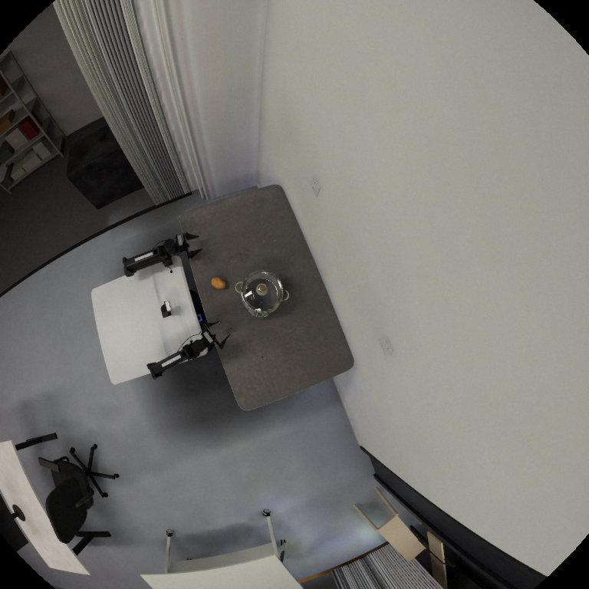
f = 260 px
Input: What's the camera's distance to point (456, 168)? Use centimetres.
Output: Roughly 47 centimeters from the viewpoint.
Input: From this vantage point, how far off is the clear lid at (261, 282)? Use centimetres.
Output: The depth is 145 centimeters.
Input: How do point (331, 221) and point (496, 174) compare, which is closer to the camera?
Output: That's point (496, 174).
